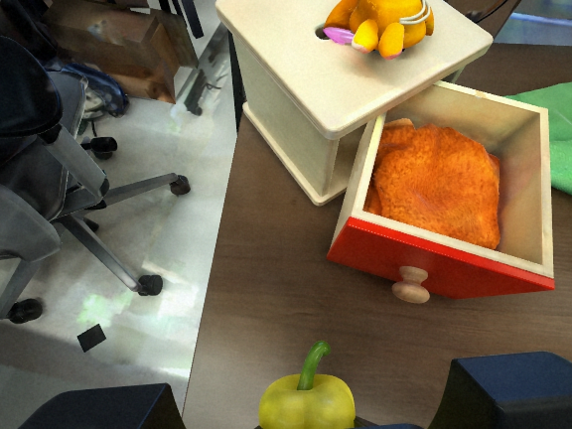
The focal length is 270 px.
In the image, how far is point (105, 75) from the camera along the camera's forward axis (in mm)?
1205

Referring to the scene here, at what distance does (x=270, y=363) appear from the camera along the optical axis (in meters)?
0.204

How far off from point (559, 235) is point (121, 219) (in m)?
1.204

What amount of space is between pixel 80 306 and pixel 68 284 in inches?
3.89

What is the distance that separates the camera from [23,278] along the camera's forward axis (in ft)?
2.779

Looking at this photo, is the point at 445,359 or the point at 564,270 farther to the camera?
the point at 564,270

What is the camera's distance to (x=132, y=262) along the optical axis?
98.6 cm

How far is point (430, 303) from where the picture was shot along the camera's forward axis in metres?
0.215

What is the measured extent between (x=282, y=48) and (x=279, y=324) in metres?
0.205

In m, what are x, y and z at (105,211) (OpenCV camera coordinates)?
(-0.695, -0.014, 1.073)

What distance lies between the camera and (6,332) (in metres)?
0.917

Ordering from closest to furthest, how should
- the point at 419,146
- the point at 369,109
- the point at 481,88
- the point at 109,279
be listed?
the point at 369,109 < the point at 419,146 < the point at 481,88 < the point at 109,279

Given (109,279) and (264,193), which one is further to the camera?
(109,279)

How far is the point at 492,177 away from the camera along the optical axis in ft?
0.612

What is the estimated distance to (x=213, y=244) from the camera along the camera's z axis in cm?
99.6

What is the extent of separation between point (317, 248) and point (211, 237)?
828 mm

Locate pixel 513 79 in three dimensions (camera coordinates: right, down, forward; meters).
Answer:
(0.283, -0.167, 0.312)
